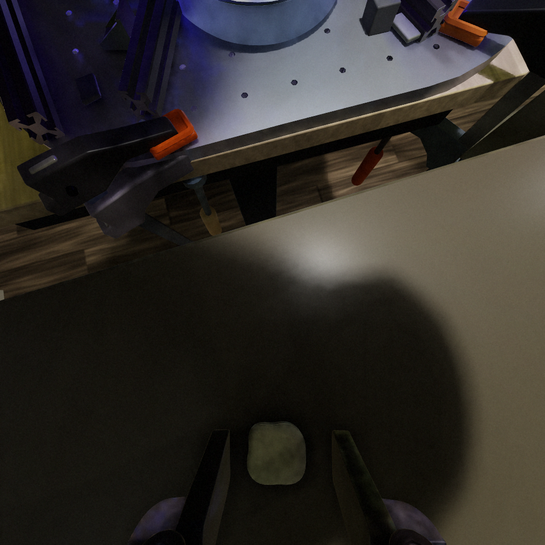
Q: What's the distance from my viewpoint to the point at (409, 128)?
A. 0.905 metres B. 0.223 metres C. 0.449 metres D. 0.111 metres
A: B
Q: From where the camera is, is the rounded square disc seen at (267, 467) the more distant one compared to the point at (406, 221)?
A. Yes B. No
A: B
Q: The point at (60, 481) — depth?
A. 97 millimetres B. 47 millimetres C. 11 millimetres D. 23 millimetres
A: A
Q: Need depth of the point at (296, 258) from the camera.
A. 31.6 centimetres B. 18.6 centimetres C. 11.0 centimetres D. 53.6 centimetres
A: C
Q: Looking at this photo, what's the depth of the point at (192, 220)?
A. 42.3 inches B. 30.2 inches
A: A
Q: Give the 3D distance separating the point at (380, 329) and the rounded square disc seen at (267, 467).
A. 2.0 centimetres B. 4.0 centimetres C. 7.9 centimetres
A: C
